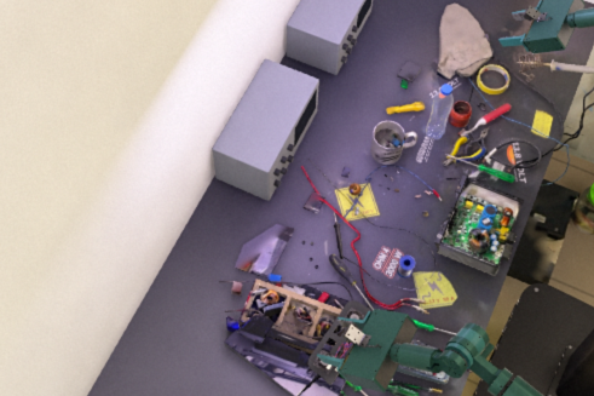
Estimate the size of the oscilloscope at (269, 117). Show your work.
Physical size ≈ 34.5 cm
Opposite edges: (235, 187), (294, 70)
Size in the image = √((294 - 235)² + (187 - 70)²) = 131 px
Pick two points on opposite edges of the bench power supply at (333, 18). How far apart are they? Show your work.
Physical size ≈ 18.6 cm
Opposite edges: (300, 2), (360, 31)
Size in the image = √((360 - 300)² + (31 - 2)²) = 67 px
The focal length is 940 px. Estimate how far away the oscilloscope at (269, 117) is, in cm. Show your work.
Depth = focal length × physical size / size in the image = 940 × 34.5 / 131 = 247.6 cm
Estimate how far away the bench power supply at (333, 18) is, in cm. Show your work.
Depth = focal length × physical size / size in the image = 940 × 18.6 / 67 = 261.0 cm
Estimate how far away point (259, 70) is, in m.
2.477
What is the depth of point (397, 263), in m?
2.357
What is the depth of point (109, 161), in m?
1.793
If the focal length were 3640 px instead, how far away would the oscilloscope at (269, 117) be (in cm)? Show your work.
Depth = focal length × physical size / size in the image = 3640 × 34.5 / 131 = 958.6 cm
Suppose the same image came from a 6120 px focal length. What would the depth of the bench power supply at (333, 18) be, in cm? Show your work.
Depth = focal length × physical size / size in the image = 6120 × 18.6 / 67 = 1699.0 cm
